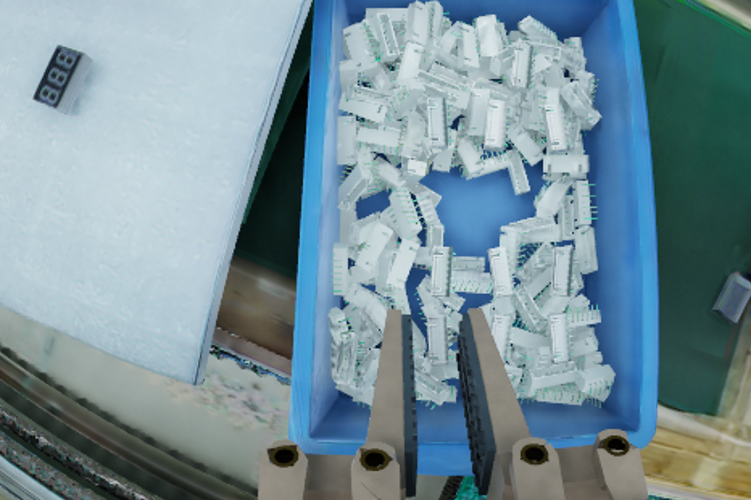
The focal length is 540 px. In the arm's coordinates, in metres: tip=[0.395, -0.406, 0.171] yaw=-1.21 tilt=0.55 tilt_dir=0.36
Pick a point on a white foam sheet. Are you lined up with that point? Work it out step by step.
White foam sheet: pixel (118, 210)
Going straight down, the gripper lands at: (421, 323)
Error right in the image ~ -0.108 m
Error up in the image ~ 0.041 m
Image right, in the arm's axes = (cos(yaw), sin(yaw)) = (cos(-1.21), sin(-1.21)) = (0.353, -0.936)
Image up, in the arm's axes = (-sin(yaw), cos(yaw)) = (0.936, 0.353)
Move = error right * image right + error up * image up = -0.108 * (0.353, -0.936) + 0.041 * (0.936, 0.353) = (0.000, 0.116) m
Target = tip + move = (0.395, -0.406) + (0.000, 0.116) = (0.395, -0.290) m
Distance to move = sqrt(0.000**2 + 0.116**2) = 0.116 m
Lined up (within 0.02 m)? 0.116 >= 0.02, so no
